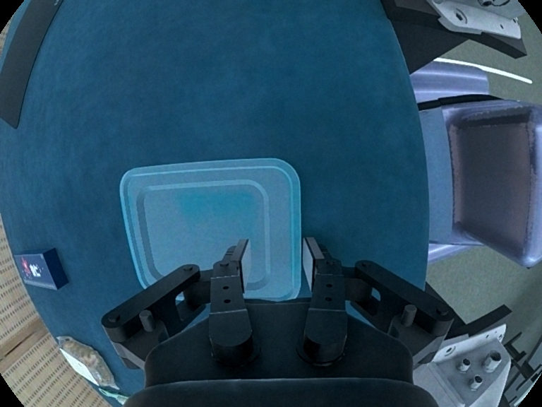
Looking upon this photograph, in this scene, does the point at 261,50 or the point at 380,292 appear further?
the point at 261,50

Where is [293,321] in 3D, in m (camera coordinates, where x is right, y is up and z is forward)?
(0.008, -0.040, 0.068)

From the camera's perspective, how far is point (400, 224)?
0.501 ft

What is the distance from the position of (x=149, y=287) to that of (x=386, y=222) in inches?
6.34

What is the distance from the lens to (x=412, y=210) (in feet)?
0.491

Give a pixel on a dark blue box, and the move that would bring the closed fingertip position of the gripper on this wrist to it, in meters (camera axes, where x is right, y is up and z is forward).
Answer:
[32,268], offset (-0.362, -0.062, 0.029)

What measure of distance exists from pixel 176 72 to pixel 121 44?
8.3 cm

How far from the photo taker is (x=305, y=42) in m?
0.130

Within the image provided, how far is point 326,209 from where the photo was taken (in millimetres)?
155

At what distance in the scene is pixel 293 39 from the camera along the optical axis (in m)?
0.130

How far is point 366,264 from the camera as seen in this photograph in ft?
0.325

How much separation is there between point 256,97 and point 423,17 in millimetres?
162

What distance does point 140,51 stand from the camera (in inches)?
5.41

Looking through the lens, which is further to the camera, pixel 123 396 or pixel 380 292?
pixel 123 396

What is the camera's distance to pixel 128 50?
0.137 metres

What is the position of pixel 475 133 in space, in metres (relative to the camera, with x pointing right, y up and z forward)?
(0.292, 0.100, 0.207)

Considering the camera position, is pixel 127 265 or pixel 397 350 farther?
pixel 127 265

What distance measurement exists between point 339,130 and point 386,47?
0.275 ft
